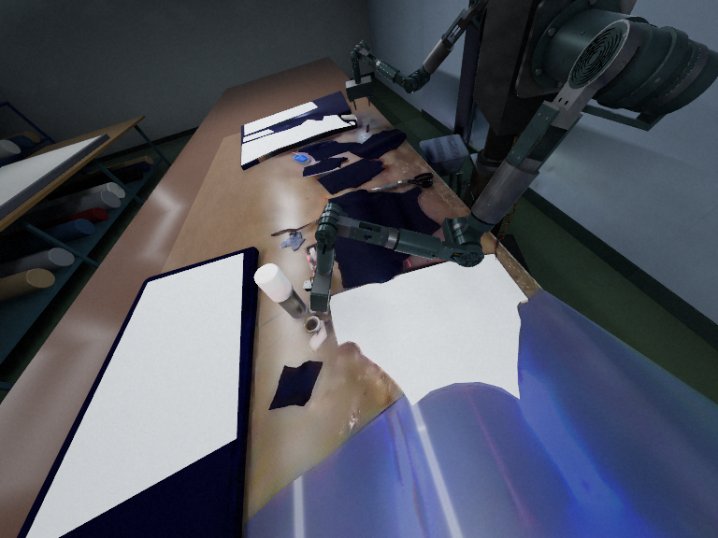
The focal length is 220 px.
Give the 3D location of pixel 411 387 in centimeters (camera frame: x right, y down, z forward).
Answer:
(12.5, 28.0, 53.1)

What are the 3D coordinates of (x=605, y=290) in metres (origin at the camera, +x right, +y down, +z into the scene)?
(1.477, 0.132, 1.347)

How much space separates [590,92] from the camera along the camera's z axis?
0.323 m

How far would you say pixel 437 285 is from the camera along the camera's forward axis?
68.4 cm

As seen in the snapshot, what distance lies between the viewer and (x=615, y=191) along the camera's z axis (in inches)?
51.08

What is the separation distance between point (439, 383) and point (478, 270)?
1.170 ft

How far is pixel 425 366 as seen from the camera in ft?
1.812

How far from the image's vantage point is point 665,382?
17.83 inches

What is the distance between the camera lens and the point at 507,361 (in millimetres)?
525

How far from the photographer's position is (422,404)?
506 mm

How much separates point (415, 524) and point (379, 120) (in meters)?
1.903

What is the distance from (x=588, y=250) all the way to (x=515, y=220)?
1.604 ft

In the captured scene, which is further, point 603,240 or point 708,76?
point 603,240

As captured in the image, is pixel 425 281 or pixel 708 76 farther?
pixel 425 281

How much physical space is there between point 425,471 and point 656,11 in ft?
6.435

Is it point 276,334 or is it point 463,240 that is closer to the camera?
point 463,240

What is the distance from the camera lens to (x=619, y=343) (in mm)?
507

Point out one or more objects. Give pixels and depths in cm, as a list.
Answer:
- large rectangular panel [152,374]: 65.6 cm
- dark navy rectangular slab [184,495]: 46.6 cm
